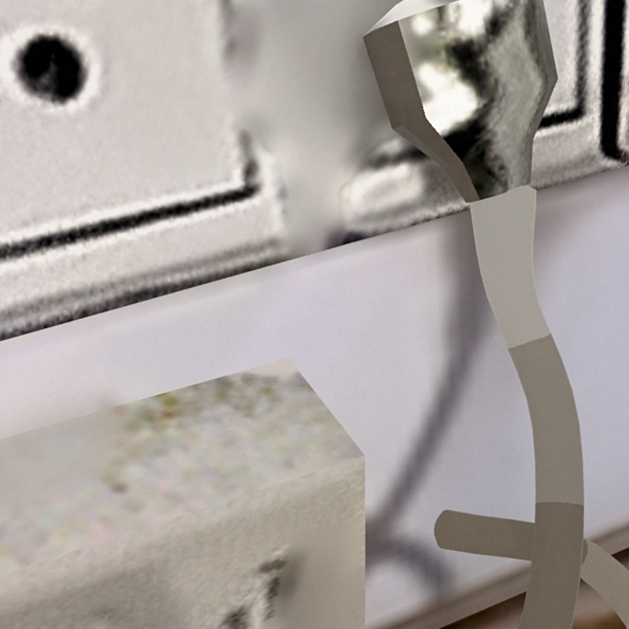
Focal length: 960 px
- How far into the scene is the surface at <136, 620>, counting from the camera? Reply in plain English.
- Somewhere near 162 mm.
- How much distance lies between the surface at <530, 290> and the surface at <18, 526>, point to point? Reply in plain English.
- Best guess: 114 mm.
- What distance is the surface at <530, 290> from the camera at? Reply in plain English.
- Approximately 204 mm.
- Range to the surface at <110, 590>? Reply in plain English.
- Close to 155 mm.
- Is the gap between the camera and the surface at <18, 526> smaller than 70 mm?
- no
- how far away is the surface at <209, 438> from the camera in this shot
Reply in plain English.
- About 169 mm.
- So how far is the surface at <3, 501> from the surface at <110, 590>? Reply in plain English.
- Around 23 mm.
